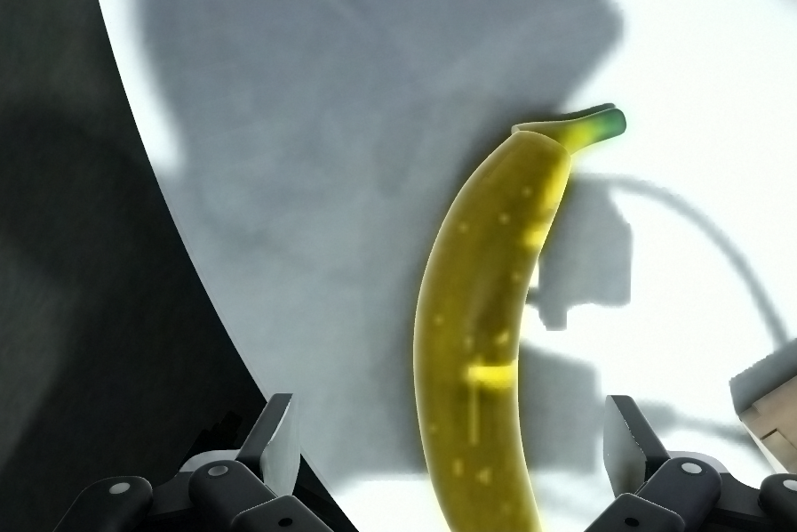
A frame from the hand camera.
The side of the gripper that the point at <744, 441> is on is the right.
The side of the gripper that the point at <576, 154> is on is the right.
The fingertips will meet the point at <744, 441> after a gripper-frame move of 113 mm right, 38 mm down and 49 mm forward.
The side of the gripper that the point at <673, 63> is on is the right.
